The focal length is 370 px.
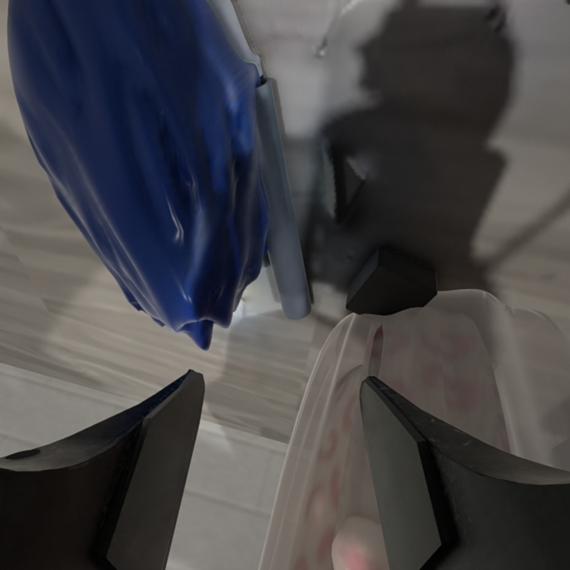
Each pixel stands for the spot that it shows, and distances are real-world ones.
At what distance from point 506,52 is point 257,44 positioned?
11.8cm

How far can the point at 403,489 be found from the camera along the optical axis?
9.5cm

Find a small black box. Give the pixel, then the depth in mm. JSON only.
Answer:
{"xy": [398, 279], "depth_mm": 246}

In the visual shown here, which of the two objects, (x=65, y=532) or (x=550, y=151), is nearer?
(x=65, y=532)

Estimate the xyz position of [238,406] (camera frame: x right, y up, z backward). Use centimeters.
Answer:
(-6.0, -15.7, -48.3)

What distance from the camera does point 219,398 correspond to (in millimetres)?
479

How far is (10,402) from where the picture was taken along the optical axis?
53.1cm

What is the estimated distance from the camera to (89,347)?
1.530 feet

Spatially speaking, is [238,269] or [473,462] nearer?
[473,462]

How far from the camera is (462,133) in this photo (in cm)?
19.8

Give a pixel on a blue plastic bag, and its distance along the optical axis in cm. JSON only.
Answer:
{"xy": [191, 186], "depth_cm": 14.4}

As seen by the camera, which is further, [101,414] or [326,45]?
[101,414]

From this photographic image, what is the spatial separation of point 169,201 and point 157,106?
3.6cm

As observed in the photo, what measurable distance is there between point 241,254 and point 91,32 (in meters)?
0.099

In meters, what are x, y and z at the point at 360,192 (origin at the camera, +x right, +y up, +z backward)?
(0.048, 0.058, -0.235)

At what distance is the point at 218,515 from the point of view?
0.459 meters

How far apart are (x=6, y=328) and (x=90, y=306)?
0.176 m

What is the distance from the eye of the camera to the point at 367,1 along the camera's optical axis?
170 mm

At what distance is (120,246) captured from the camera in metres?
0.165
